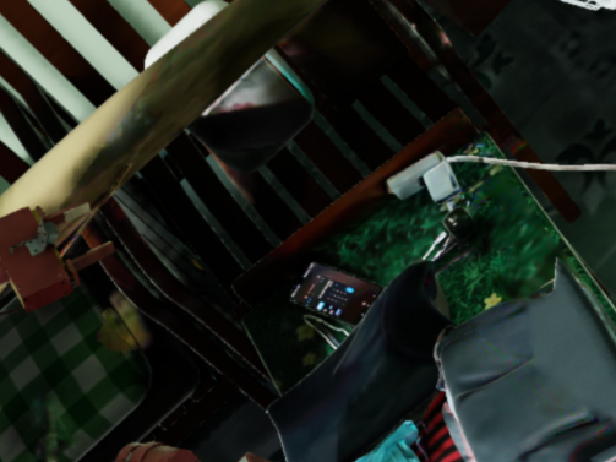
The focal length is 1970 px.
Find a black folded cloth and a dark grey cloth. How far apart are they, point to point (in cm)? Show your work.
Black folded cloth: at (403, 359), depth ~ 286.3 cm
Dark grey cloth: at (514, 440), depth ~ 258.5 cm
Gap across the image ~ 19.3 cm
Depth gap = 286.3 - 258.5 = 27.8 cm
Total distance = sqrt(gap across the image**2 + depth gap**2) = sqrt(19.3**2 + 27.8**2) = 33.8 cm
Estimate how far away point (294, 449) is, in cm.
290.9
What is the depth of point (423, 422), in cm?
280.2
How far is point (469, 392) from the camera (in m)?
2.659
